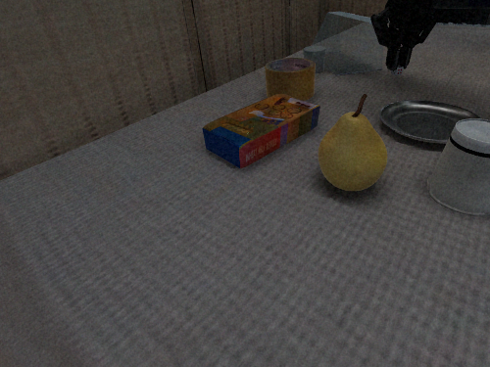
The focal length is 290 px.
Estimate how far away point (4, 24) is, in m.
0.37
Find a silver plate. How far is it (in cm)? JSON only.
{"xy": [425, 114], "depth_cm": 46.6}
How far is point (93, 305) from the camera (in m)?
0.23
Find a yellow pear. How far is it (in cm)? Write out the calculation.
Pixel: (348, 152)
Opposite edges: (339, 118), (364, 188)
Apparent size = sqrt((364 - 339)^2 + (188 - 118)^2) = 74 px
Actual size: about 7.6 cm
Distance = focal length * actual size / apparent size = 290 * 7.6 / 74 = 29.8 cm
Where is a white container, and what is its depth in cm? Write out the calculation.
Pixel: (481, 187)
Opposite edges: (462, 213), (481, 119)
Apparent size = sqrt((481 - 462)^2 + (213 - 119)^2) = 96 px
Actual size: about 9.5 cm
Distance = focal length * actual size / apparent size = 290 * 9.5 / 96 = 28.7 cm
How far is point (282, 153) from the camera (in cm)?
39.4
